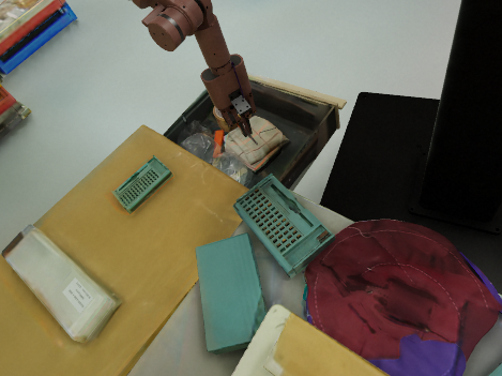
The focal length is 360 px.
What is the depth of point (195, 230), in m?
0.66
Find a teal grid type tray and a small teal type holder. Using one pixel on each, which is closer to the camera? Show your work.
Teal grid type tray: pixel (298, 258), depth ≈ 41.6 cm
Small teal type holder: pixel (141, 190), depth ≈ 74.4 cm
Compare the depths: 41.6 < 74.4
Answer: teal grid type tray
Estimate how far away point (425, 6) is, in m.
1.72
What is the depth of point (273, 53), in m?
1.87
